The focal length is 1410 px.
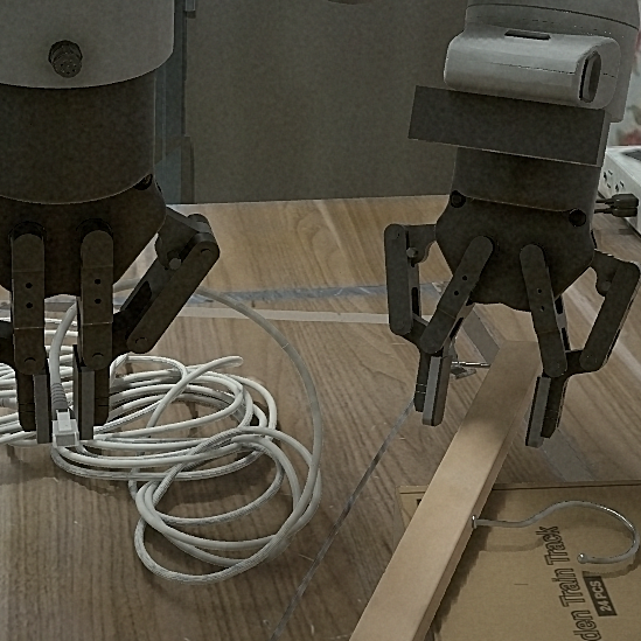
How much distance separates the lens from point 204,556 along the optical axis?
0.785 m

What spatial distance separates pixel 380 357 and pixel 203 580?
0.325 meters

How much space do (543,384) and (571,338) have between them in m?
0.349

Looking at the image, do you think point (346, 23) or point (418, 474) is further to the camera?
point (346, 23)

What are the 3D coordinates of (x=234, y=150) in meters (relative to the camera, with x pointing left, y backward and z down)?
(0.155, -2.531, -0.306)

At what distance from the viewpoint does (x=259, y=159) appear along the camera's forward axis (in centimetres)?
254.7

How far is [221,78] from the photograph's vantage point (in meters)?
2.474

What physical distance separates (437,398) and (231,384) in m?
0.215

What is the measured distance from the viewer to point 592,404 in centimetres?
97.0

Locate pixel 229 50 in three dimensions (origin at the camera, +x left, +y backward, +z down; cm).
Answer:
(15.8, -245.7, -46.9)

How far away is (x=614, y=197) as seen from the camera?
1254 millimetres

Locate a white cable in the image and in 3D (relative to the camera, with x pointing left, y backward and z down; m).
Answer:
[151,497], at (0.099, -0.824, 0.104)

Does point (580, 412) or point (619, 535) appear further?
point (580, 412)

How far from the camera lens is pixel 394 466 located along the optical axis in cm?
88.8

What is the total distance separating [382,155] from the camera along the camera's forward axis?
8.488 feet

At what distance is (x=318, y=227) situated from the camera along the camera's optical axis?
4.152 ft

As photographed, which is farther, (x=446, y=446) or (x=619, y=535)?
(x=446, y=446)

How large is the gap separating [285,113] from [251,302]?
1.454 meters
